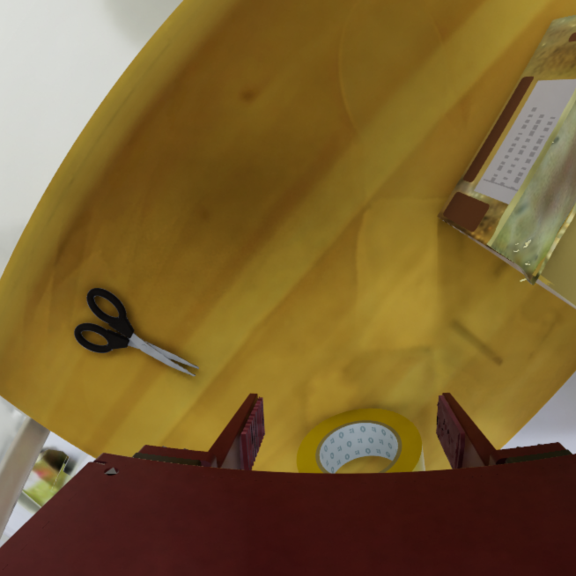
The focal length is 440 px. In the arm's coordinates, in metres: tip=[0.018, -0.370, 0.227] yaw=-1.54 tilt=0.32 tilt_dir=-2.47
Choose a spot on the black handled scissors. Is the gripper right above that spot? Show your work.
Black handled scissors: at (158, 353)
Spot straight below the gripper: (303, 273)
Offset right in the image: about -0.141 m
Offset up in the image: about -0.068 m
Image right, in the arm's axes = (cos(yaw), sin(yaw)) = (cos(-1.54), sin(-1.54)) = (0.031, -1.000)
Image up, in the arm's axes = (-sin(yaw), cos(yaw)) = (1.000, 0.031)
Move = offset right * image right + offset up * image up = -0.141 * (0.031, -1.000) + (-0.068) * (1.000, 0.031) = (-0.072, 0.139) m
New position = tip + move = (0.018, -0.370) + (-0.072, 0.139) = (-0.054, -0.231) m
Length of the move = sqrt((-0.072)^2 + 0.139^2) = 0.157 m
Lined up (within 0.02 m)? 0.157 >= 0.02, so no
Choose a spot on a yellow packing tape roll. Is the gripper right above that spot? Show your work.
Yellow packing tape roll: at (342, 438)
Spot straight below the gripper: (303, 273)
Offset right in the image: about 0.031 m
Offset up in the image: about -0.177 m
Image right, in the arm's axes = (cos(yaw), sin(yaw)) = (cos(-1.54), sin(-1.54)) = (0.031, -1.000)
Image up, in the arm's axes = (-sin(yaw), cos(yaw)) = (1.000, 0.031)
Move = offset right * image right + offset up * image up = 0.031 * (0.031, -1.000) + (-0.177) * (1.000, 0.031) = (-0.176, -0.036) m
New position = tip + move = (0.018, -0.370) + (-0.176, -0.036) = (-0.158, -0.406) m
Length of the move = sqrt((-0.176)^2 + (-0.036)^2) = 0.180 m
Lined up (within 0.02 m)? 0.180 >= 0.02, so no
